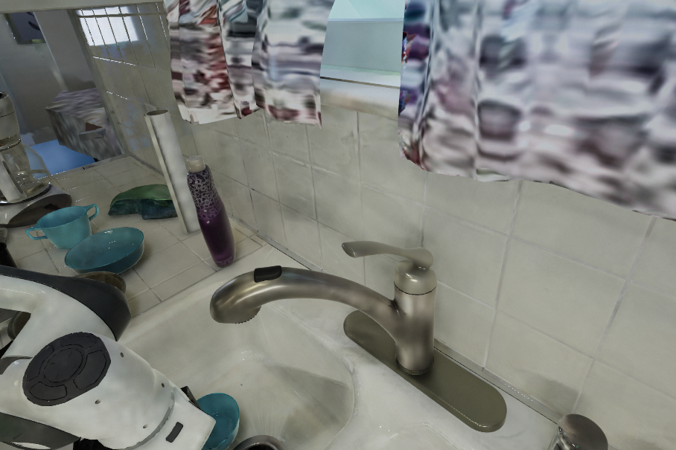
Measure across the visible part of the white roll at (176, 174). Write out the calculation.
Physical size ~ 28.2 cm
Edges: (155, 110), (195, 230)
Size in pixels = sqrt((195 - 155)**2 + (230 - 110)**2) = 126 px
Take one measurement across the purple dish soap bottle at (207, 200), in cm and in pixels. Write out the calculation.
Physical size ~ 23.0 cm
Edges: (193, 156), (228, 266)
Size in pixels = sqrt((228 - 193)**2 + (266 - 156)**2) = 115 px
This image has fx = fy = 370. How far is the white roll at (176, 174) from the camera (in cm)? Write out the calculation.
Distance from the camera = focal length * physical size / size in pixels = 370 * 28.2 / 126 = 82.8 cm
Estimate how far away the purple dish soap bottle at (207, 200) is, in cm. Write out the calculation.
Distance from the camera = focal length * physical size / size in pixels = 370 * 23.0 / 115 = 74.0 cm
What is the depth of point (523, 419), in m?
0.461
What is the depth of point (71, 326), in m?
0.425
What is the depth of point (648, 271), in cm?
32.6
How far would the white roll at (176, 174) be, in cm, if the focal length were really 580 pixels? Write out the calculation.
Distance from the camera = focal length * physical size / size in pixels = 580 * 28.2 / 126 = 129.8 cm
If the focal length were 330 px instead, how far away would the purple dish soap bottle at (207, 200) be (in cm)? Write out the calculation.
Distance from the camera = focal length * physical size / size in pixels = 330 * 23.0 / 115 = 66.0 cm
